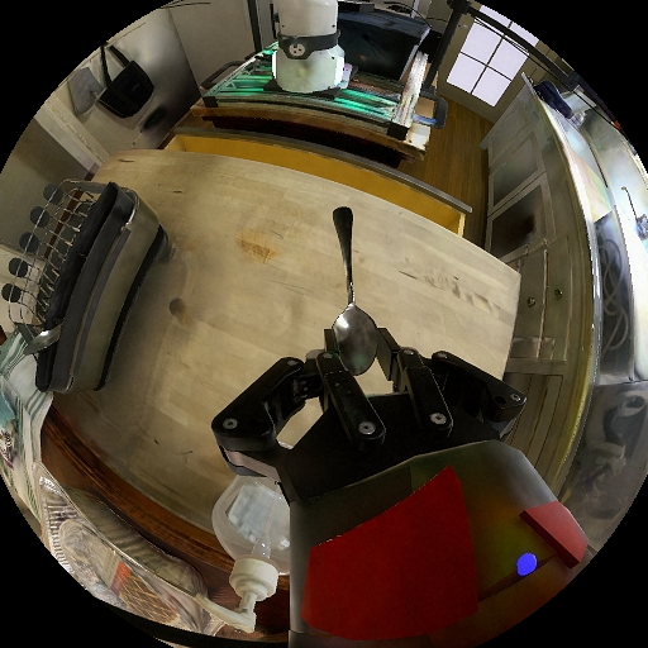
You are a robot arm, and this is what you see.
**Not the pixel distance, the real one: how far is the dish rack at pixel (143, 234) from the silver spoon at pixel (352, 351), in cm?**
32.6

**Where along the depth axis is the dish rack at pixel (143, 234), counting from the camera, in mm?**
268

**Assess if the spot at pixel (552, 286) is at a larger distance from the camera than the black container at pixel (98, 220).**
Yep

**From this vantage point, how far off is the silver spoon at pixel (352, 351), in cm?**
17.6

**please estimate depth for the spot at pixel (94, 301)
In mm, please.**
220

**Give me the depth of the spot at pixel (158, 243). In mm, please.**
304

